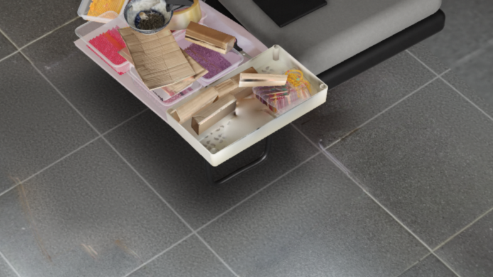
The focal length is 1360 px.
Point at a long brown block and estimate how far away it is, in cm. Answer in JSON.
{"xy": [213, 43], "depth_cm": 332.1}
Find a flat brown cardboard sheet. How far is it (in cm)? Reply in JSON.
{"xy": [177, 85], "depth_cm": 318.6}
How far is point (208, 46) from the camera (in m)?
3.334
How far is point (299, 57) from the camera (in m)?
3.389
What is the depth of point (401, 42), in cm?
353.4
